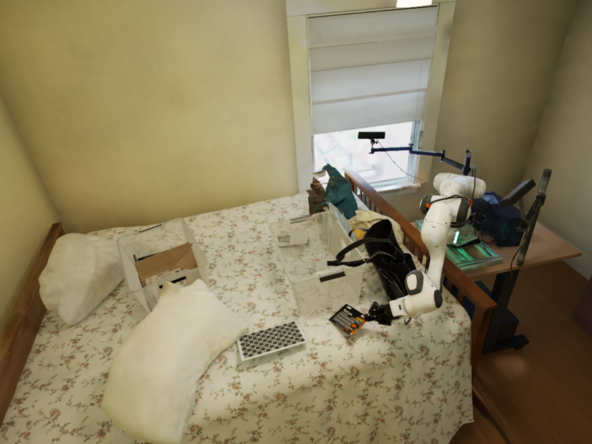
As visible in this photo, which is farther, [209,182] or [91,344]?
[209,182]

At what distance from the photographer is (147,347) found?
150.6cm

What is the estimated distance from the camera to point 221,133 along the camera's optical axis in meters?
2.666

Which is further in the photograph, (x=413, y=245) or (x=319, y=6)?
(x=319, y=6)

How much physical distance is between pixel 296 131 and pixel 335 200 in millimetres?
747

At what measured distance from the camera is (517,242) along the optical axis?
2096 millimetres

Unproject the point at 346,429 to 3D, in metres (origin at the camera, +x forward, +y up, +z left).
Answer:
(1.743, -0.970, -0.236)

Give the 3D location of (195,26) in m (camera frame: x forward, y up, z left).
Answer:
(2.281, 1.195, 0.616)

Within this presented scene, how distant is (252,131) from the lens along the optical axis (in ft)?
8.879

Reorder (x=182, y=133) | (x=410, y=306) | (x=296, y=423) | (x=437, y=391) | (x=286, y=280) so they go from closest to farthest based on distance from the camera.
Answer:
(x=410, y=306), (x=296, y=423), (x=437, y=391), (x=286, y=280), (x=182, y=133)

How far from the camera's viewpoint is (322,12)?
2.378 m

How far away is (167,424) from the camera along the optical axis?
1359mm

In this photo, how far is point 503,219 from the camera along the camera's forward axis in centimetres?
201.3

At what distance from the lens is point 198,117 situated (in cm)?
257.0

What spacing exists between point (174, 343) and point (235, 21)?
1908mm

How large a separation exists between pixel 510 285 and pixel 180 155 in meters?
2.274

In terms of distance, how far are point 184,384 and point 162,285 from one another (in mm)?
496
